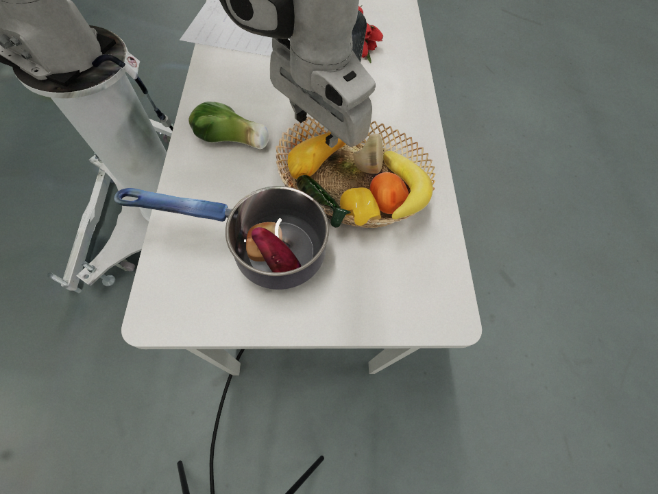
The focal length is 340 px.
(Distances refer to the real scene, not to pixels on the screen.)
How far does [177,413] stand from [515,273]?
1.44 m

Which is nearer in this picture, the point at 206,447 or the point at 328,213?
the point at 328,213

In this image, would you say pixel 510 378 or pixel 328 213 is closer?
pixel 328 213

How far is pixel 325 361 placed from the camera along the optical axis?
49.98 inches

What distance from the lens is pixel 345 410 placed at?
120.2cm

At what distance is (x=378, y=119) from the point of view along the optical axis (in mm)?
794

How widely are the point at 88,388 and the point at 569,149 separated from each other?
2.45 metres

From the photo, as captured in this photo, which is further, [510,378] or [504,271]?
[504,271]

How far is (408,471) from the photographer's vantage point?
3.719 feet

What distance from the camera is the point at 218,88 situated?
0.80 metres

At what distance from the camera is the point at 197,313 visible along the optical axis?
57.2 centimetres

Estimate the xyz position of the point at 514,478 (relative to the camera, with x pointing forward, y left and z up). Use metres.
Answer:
(1.141, -0.632, -0.787)

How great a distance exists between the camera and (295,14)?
420mm

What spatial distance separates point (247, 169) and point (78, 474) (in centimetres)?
110.9

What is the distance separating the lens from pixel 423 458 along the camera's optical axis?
3.778 feet

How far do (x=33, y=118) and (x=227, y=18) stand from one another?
4.446ft

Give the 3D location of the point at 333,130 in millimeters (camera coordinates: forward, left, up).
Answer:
(562, -8, 191)
